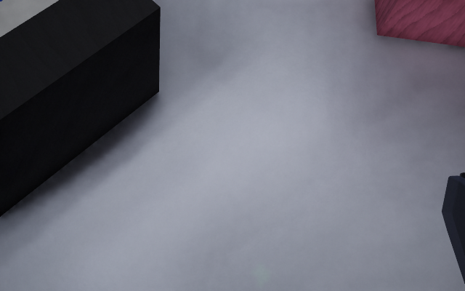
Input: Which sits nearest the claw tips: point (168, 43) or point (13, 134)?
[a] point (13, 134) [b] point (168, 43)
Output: a
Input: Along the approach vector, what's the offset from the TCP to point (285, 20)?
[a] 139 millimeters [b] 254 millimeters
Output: a
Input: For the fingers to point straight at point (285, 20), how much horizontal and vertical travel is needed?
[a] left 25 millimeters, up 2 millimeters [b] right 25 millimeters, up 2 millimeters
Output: b
